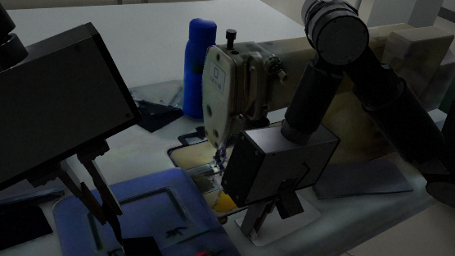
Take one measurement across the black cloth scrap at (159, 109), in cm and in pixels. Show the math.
Real size ≈ 8.2 cm
Opposite edges: (139, 106), (179, 112)
Size in pixels = √((179 - 139)² + (112 - 106)²) = 40 px
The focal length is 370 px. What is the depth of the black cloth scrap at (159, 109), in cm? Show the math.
Depth = focal length × real size / size in pixels = 370 × 8.2 / 40 = 75.8 cm
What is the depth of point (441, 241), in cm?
155.4
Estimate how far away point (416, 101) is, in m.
0.46
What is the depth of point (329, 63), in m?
0.40
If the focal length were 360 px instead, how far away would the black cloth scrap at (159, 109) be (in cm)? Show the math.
Depth = focal length × real size / size in pixels = 360 × 8.2 / 40 = 73.8 cm
